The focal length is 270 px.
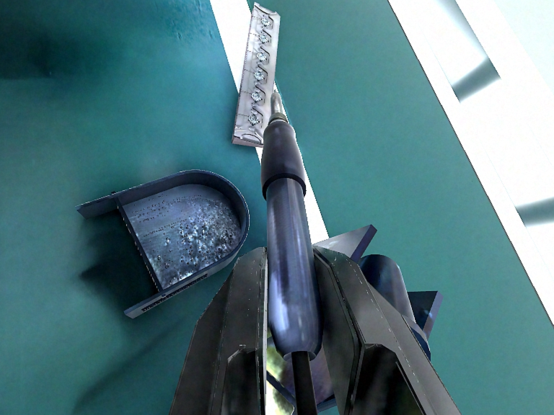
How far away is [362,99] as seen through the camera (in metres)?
0.371

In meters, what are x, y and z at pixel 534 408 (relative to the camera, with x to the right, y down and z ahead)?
(0.287, 0.225, 0.299)

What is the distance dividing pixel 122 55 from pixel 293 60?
19.6 centimetres

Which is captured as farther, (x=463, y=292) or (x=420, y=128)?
(x=420, y=128)

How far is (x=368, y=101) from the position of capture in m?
0.375

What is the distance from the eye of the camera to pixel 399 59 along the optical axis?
0.443 m

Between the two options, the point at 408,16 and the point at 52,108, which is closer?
the point at 52,108

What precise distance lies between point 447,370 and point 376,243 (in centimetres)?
14.5

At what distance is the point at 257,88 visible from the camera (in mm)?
287

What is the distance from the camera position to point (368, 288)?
0.208ft

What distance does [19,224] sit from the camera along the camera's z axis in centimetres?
18.3

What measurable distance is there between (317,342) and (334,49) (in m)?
0.418

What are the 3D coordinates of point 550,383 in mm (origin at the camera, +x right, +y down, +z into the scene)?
(328, 212, 322)

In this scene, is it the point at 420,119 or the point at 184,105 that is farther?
the point at 420,119

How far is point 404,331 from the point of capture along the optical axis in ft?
0.197

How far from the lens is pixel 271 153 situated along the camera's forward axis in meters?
0.127

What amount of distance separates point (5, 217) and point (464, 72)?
2.277ft
